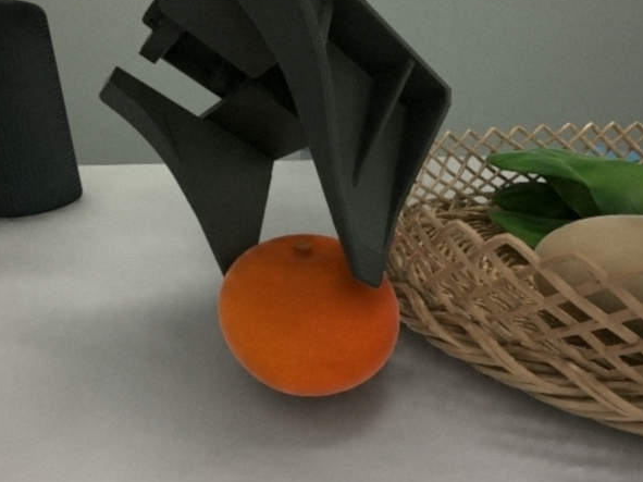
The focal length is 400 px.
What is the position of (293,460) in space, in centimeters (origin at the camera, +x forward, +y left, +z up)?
(14.2, 1.2, -7.3)

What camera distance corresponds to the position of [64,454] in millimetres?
133

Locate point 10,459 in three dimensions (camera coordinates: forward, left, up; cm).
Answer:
(12.9, 11.0, -7.7)

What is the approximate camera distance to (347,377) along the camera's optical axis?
146mm

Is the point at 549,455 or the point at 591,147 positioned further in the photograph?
the point at 591,147

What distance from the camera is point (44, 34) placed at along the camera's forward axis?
306 millimetres

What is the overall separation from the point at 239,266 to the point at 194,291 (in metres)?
0.081

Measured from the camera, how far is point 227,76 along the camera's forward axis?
0.183 meters

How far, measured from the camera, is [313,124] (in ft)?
0.420

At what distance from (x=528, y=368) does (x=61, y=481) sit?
0.552ft

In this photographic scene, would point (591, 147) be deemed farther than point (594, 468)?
Yes

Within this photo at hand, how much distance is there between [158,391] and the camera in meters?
0.162

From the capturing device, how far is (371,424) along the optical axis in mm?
158

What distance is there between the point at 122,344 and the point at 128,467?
0.067 meters

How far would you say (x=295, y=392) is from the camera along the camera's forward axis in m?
0.149

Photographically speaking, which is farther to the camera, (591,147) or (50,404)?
(591,147)

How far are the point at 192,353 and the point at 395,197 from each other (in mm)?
115
